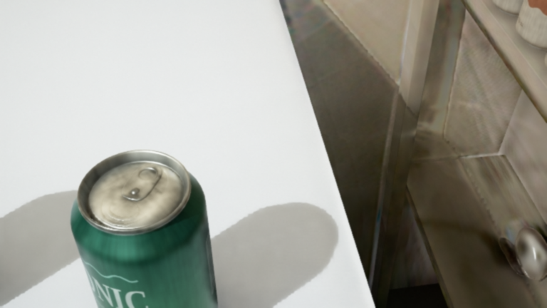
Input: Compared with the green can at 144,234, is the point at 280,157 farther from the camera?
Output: yep
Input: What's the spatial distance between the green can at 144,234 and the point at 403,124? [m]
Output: Just about 0.778 m.
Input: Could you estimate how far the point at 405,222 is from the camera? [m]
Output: Around 1.304 m.
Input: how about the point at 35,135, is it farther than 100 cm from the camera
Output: nope
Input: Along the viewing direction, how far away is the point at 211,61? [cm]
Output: Close to 58.1 cm.
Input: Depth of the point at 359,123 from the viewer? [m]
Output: Roughly 1.082 m from the viewpoint.
